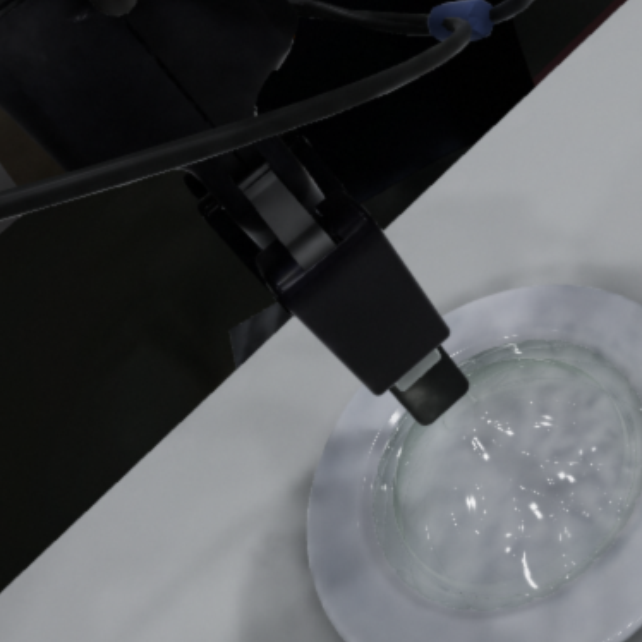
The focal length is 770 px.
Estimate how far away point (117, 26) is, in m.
0.164
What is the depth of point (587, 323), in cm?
35.0
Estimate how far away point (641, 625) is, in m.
0.248
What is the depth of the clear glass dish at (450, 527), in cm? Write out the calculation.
True size ≈ 12.0 cm
Edges: (400, 577), (624, 374)
Size in pixels = √((624 − 400)² + (577 − 374)²) = 302 px
Distance = focal length × true size ÷ size in pixels = 770 × 12.0 ÷ 302 = 30.6 cm
